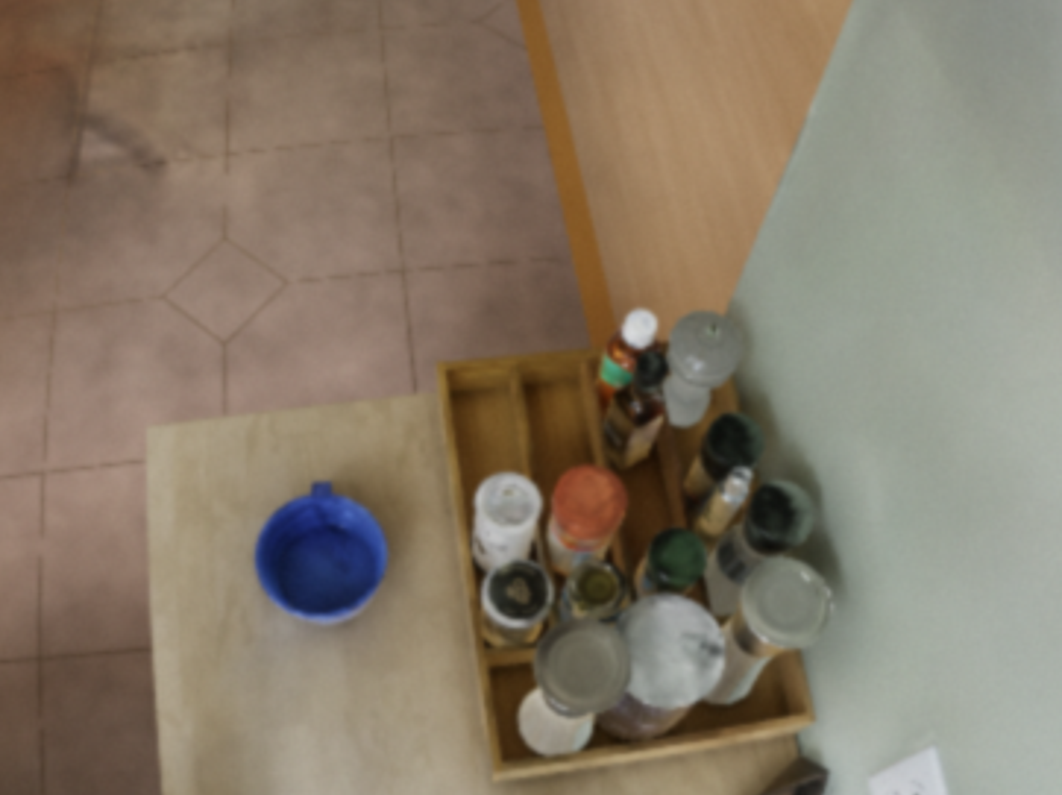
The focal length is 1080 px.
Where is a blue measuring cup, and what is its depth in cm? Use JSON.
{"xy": [315, 567], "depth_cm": 91.2}
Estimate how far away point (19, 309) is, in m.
2.02
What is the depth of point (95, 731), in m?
1.72
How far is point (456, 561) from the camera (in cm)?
92.9
